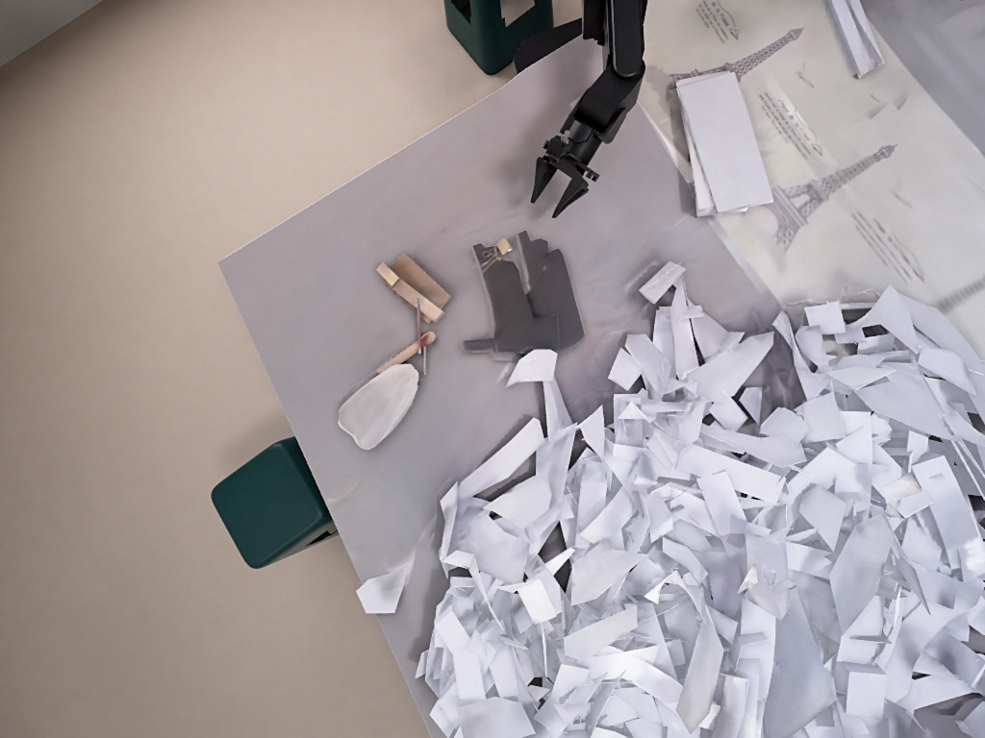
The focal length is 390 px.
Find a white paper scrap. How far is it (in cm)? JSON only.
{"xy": [733, 366], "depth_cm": 71.6}
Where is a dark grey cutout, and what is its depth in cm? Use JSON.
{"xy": [547, 288], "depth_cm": 80.0}
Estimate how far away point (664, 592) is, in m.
0.658
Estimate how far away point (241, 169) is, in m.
1.746
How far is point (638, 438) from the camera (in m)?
0.681
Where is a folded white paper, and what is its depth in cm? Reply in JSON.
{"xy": [719, 150], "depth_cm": 73.8}
